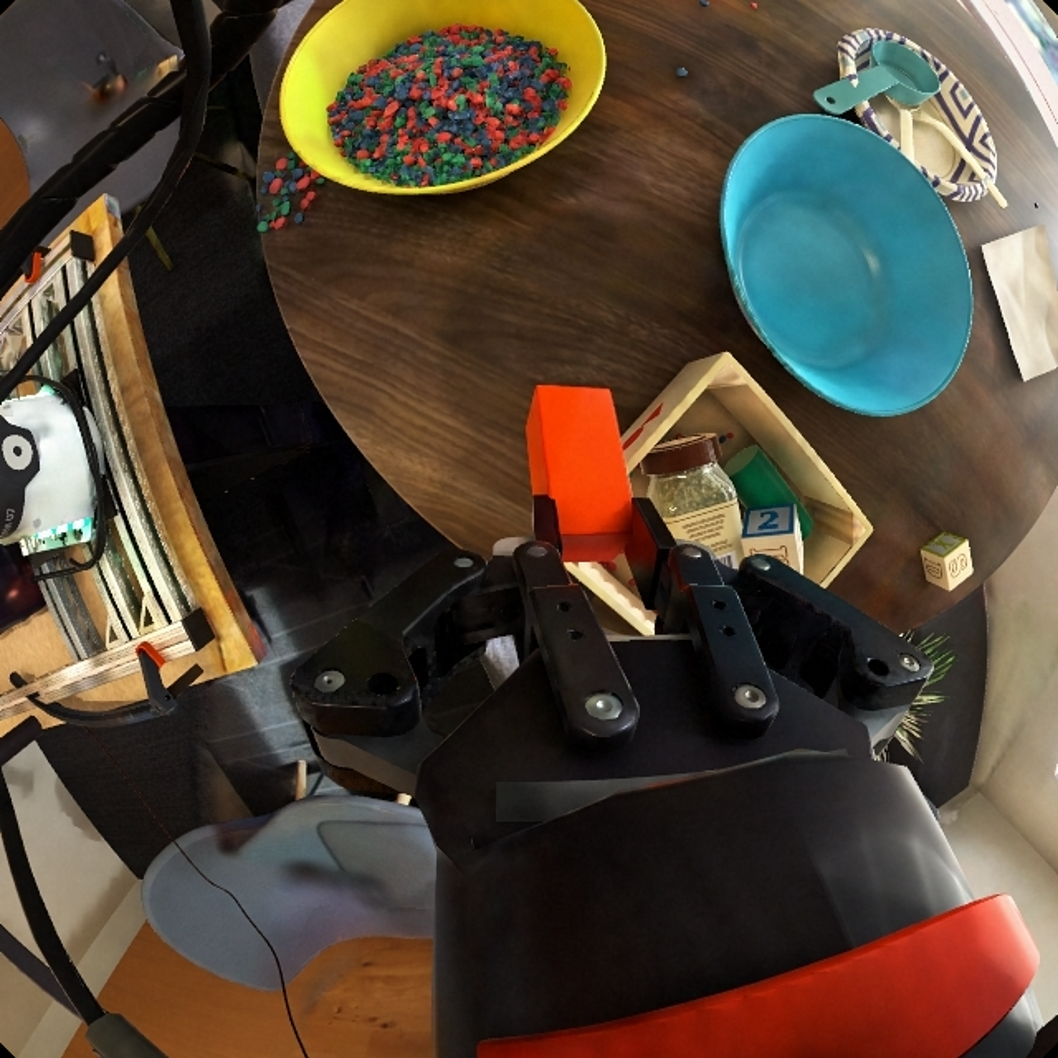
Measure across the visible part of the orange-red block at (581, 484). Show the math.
Actual size: about 6.5 cm
Opposite edges: (571, 387), (589, 561)
Size in pixels = sqrt((589 - 571)^2 + (561 - 387)^2) = 175 px
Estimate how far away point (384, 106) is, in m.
0.202
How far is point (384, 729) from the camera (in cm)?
8.1
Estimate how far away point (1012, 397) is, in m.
0.277
